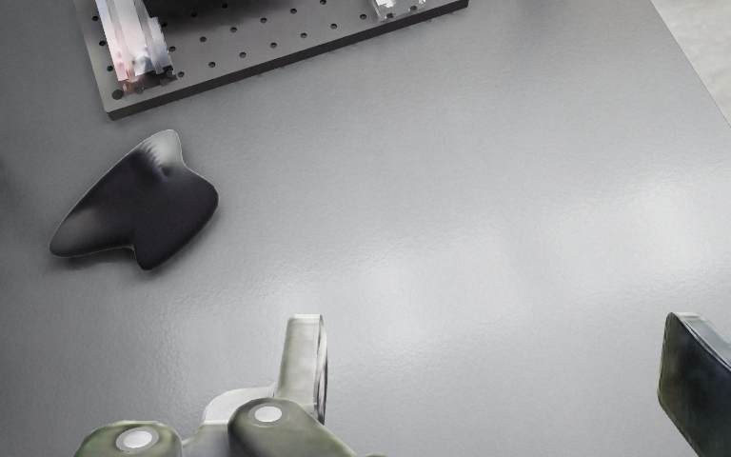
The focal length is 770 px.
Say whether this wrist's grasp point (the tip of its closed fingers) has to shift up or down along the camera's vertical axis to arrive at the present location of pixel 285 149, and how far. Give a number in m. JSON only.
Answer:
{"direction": "up", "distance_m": 0.083}

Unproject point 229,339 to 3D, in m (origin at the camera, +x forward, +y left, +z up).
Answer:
(0.527, 0.093, -0.076)

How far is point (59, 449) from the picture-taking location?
502 mm

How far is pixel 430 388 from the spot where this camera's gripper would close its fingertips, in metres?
0.35

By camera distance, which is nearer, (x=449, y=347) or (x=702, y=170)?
(x=449, y=347)

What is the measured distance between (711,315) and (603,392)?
9.5cm

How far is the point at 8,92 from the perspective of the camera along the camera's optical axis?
0.60 metres

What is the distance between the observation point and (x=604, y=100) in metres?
0.59

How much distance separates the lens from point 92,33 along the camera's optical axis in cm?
60.9

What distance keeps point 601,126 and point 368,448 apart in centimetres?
29.5

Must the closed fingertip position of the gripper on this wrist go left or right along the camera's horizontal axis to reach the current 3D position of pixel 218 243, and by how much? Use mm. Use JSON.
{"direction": "left", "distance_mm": 132}

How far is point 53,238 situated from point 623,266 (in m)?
0.40

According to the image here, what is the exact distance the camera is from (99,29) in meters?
0.61

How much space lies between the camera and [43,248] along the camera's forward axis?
55.5cm

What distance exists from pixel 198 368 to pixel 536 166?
0.28 metres

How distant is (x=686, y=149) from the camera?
0.57 meters

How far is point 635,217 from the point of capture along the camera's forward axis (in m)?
0.56

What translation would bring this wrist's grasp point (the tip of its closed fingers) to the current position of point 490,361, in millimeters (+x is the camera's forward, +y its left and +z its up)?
(348, -58, -66)

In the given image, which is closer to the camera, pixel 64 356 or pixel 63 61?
pixel 64 356

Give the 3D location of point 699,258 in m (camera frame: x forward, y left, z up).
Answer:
(0.543, -0.235, -0.021)

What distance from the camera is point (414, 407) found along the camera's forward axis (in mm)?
508

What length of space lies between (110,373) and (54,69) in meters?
0.25

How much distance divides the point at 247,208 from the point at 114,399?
0.527 ft

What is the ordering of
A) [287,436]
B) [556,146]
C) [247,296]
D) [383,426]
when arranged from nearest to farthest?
[287,436], [383,426], [247,296], [556,146]

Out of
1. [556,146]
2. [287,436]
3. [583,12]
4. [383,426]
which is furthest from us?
[583,12]

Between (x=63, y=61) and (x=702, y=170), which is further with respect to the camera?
(x=63, y=61)

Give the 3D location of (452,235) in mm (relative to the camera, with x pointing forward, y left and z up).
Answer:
(553, -63, -5)
